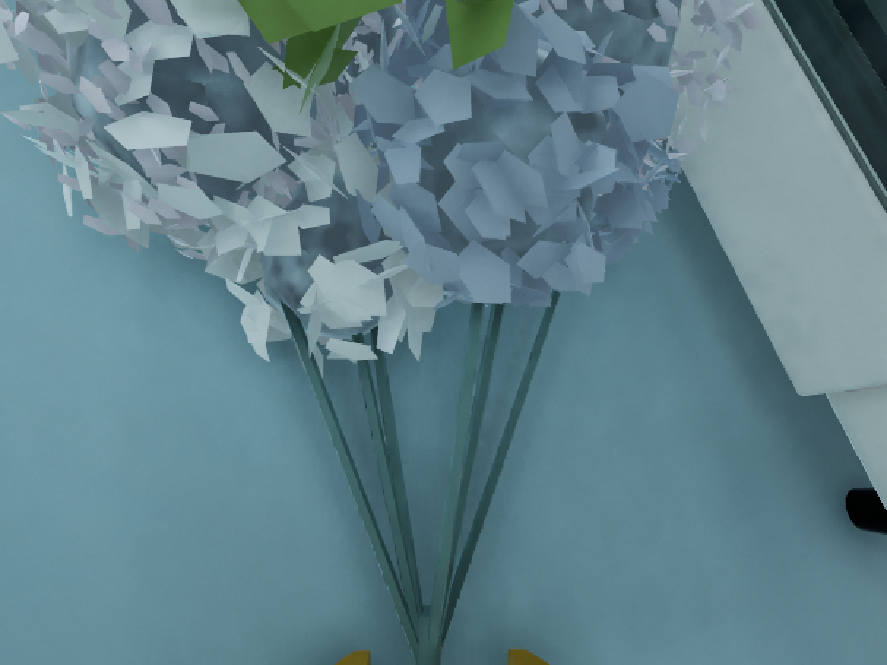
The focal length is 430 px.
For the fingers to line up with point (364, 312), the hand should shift 1.5 centimetres to the left.
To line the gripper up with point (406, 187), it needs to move 0.7 centimetres to the left.
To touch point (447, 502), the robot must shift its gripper 0.1 centimetres to the right, 4.2 centimetres up and 0.6 centimetres forward.
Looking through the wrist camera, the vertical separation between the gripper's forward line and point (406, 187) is 10.4 centimetres up.
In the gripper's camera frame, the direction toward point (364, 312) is up.
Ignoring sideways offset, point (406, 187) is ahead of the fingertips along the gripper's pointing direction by 1.5 centimetres.
